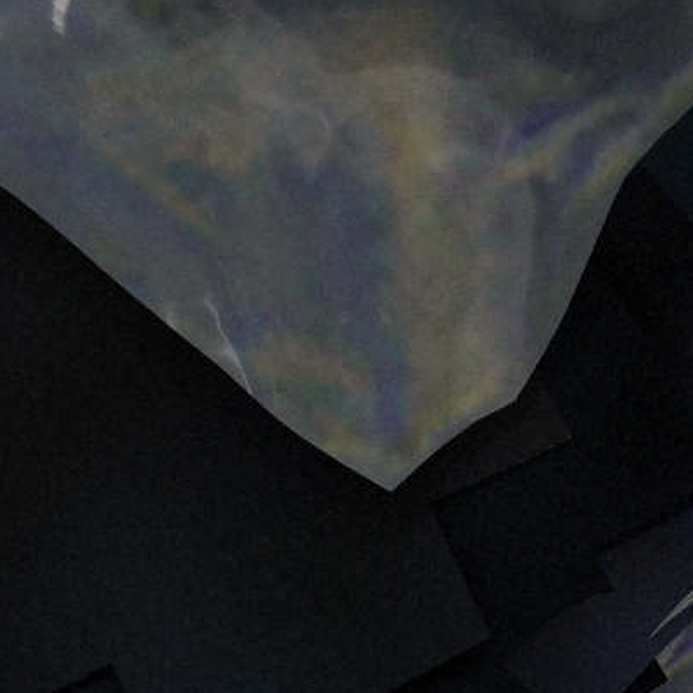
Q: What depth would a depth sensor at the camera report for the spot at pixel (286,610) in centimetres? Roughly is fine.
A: 18 centimeters
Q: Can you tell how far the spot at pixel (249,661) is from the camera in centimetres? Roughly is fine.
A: 18 centimeters
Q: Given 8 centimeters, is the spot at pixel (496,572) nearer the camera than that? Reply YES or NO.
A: NO
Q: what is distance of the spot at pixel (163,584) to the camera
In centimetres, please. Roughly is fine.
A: 18 centimeters
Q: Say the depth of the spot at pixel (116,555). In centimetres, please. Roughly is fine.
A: 18 centimeters
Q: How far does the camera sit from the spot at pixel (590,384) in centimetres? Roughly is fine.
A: 20 centimeters
